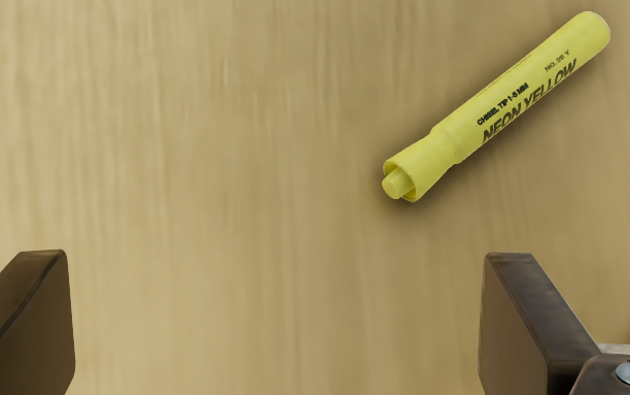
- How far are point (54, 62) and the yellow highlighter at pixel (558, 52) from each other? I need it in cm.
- 19.6 centimetres
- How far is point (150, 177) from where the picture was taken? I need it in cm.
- 31.2 centimetres
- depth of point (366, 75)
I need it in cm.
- 34.5 centimetres
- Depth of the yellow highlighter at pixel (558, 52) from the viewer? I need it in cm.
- 34.8 centimetres
